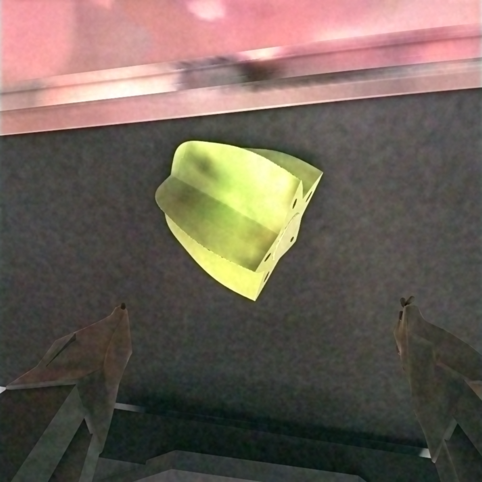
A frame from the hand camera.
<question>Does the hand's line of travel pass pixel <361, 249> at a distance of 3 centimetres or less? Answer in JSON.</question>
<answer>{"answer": false}</answer>
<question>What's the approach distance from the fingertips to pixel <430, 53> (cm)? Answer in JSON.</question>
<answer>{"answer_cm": 6.0}</answer>
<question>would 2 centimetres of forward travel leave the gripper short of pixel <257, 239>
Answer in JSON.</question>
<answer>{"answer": true}</answer>
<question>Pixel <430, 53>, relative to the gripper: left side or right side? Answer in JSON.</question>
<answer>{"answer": "right"}</answer>
